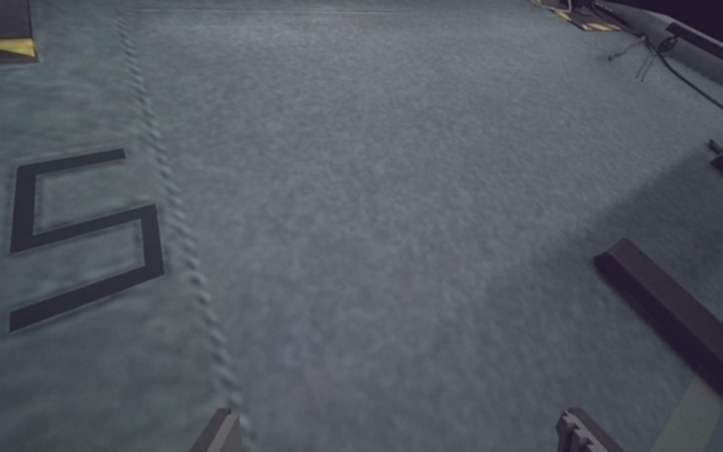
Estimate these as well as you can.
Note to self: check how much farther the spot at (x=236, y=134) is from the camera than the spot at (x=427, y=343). Around 10.6 cm.
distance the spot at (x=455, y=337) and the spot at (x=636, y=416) Around 21.0 cm.
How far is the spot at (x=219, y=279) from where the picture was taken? Around 26.7 cm.
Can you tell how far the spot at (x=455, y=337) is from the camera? Around 28.4 cm.
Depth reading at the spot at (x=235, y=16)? Around 56.5 cm.
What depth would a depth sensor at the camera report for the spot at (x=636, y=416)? Around 27.7 cm.
